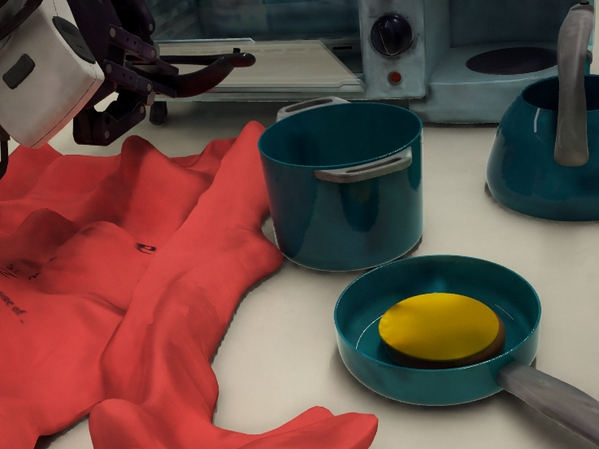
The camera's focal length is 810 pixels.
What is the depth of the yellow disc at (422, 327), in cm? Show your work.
Actual span ≈ 6.7 cm
Endpoints: (378, 327), (499, 327)
Span in the image = 499 − 378 = 121 px
Depth = focal length × actual span / span in the image = 810 × 6.7 / 121 = 44.9 cm
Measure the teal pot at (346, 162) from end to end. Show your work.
Actual span ≈ 10.7 cm
Endpoints: (264, 184), (423, 182)
Span in the image = √((423 − 264)² + (184 − 182)²) = 159 px
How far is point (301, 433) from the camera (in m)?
0.358
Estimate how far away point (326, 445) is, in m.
0.338
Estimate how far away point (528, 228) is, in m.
0.572
